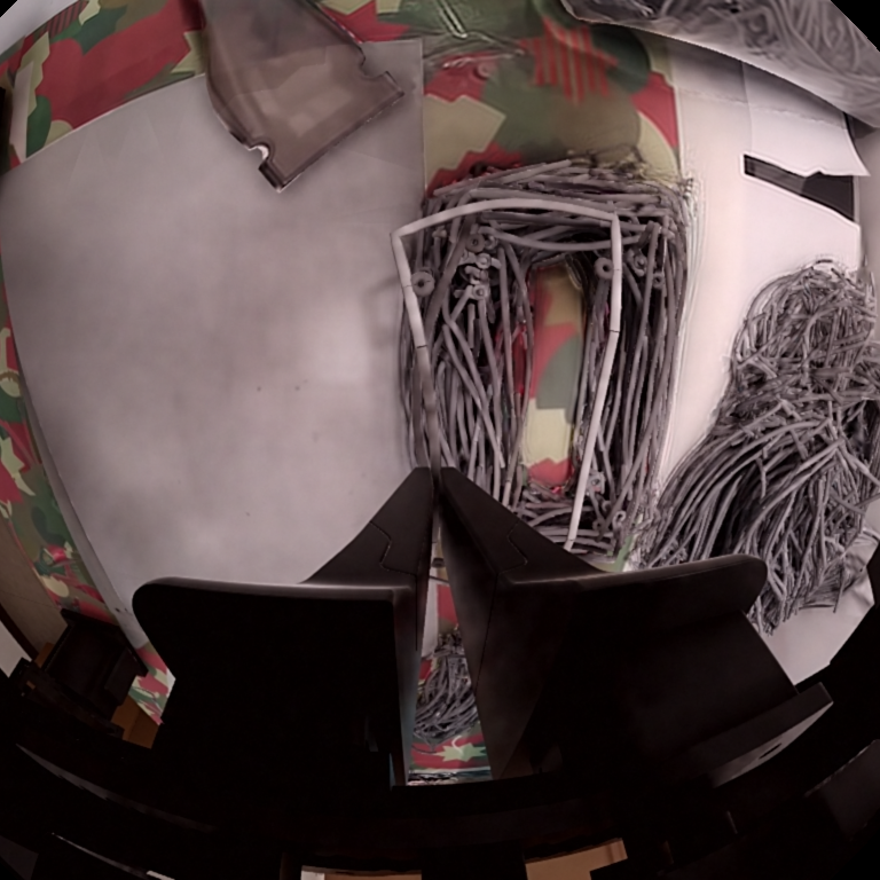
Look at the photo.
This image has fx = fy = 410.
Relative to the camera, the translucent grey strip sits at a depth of 3.8 in.
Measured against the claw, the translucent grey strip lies left.
